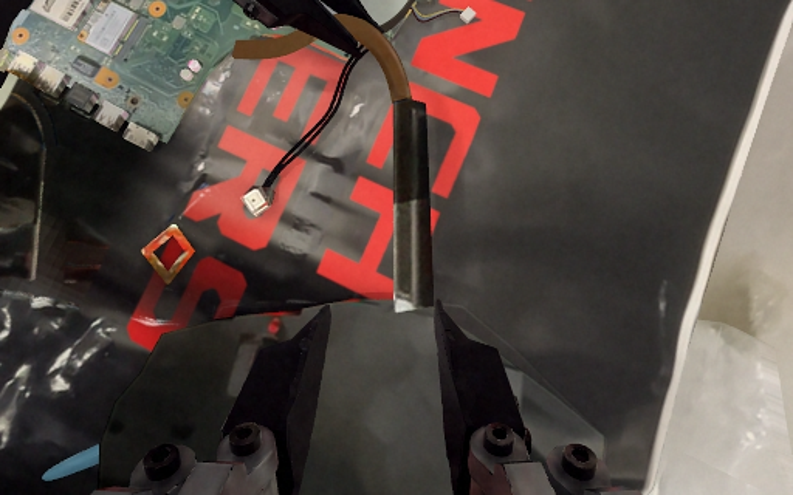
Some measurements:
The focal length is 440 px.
Work out how far the gripper fingertips are from the black cable at pixel (251, 197). (in m)
0.127 m.
Lateral shift needed to align the end effector with the light blue handle at pixel (81, 460)? (in m)
0.148 m to the left.
Should the TCP slide left or right to align with the surface at (446, 494)?
Right.
how much to nudge the hand left or right for the surface at (431, 436)
(in m)
0.022 m to the right.
What distance lies between the heat pipe at pixel (408, 235) and the tips of the gripper? (in m)
0.035 m.
Compute the x-y correction (gripper frame, no approach) needed to point the gripper at the surface at (102, 76). (in m)
0.163 m to the left, 0.069 m up.
